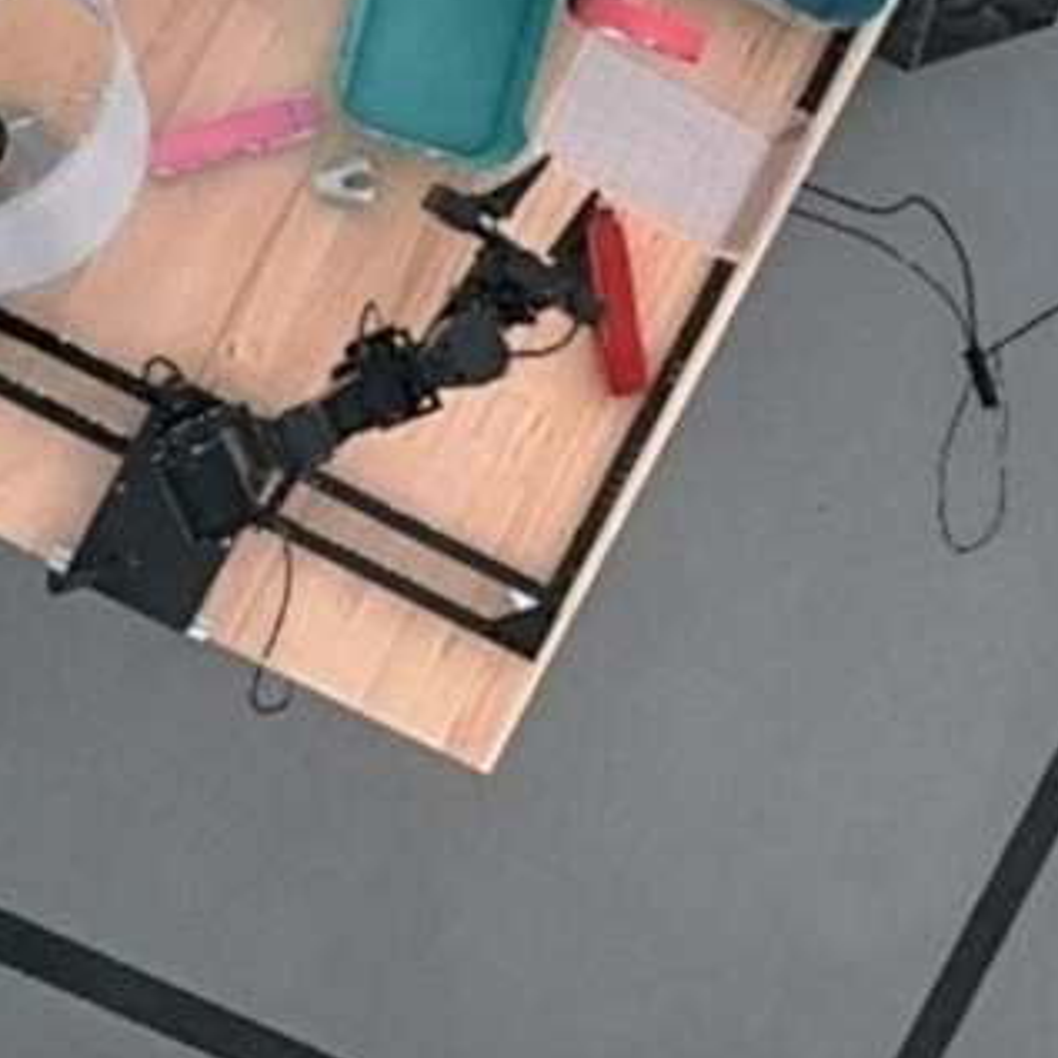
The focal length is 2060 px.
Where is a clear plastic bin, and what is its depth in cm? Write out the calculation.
Location: (652, 158)
Edges: (560, 72), (790, 201)
Size in the image = sqrt((790 - 560)**2 + (201 - 72)**2) = 264 px
True size ~ 24.8 cm
Depth = focal length * true size / size in the image = 2060 * 24.8 / 264 = 193.5 cm
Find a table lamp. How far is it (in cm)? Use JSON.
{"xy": [58, 201], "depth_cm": 139.7}
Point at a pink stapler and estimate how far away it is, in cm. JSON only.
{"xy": [165, 158], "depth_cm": 183.1}
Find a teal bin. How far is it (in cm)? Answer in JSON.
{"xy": [468, 18], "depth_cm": 195.8}
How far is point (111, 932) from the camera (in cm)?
281.3
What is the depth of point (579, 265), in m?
1.76
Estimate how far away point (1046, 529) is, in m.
3.05
